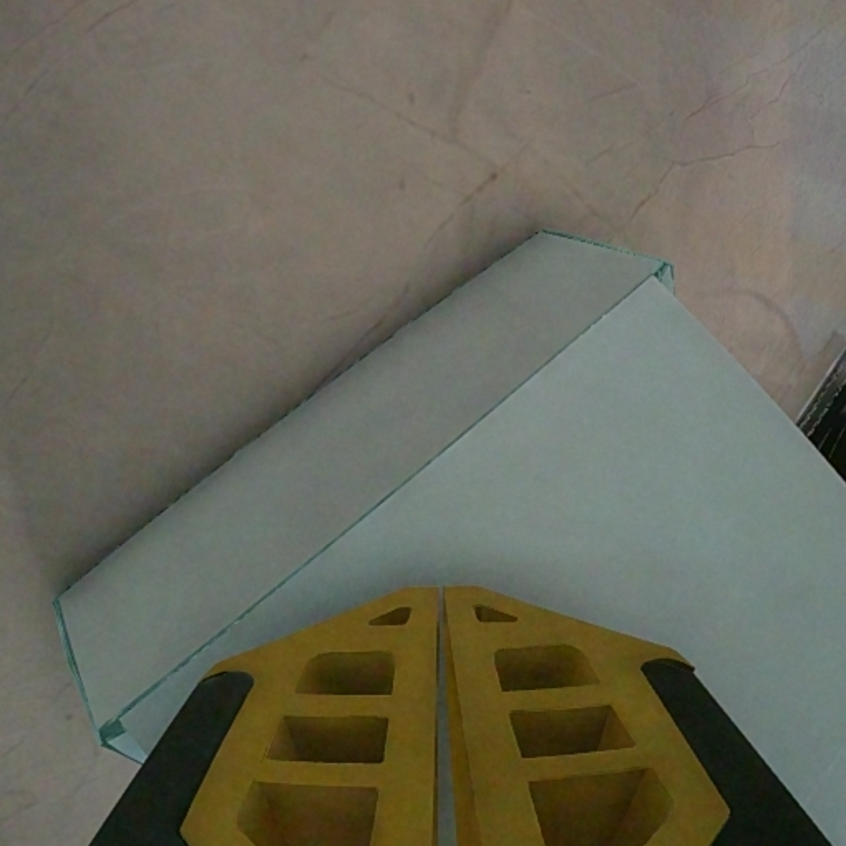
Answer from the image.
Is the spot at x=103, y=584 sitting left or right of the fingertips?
left

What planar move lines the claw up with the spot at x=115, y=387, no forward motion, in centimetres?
left: 6.1 centimetres, up: 2.3 centimetres

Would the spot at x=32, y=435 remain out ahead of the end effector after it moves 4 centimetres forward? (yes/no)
no

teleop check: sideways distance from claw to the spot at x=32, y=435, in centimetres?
left: 7.6 centimetres

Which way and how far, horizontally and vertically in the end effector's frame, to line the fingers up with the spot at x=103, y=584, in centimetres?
left: 6.8 centimetres, down: 1.4 centimetres

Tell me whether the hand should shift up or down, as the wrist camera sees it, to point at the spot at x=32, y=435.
up

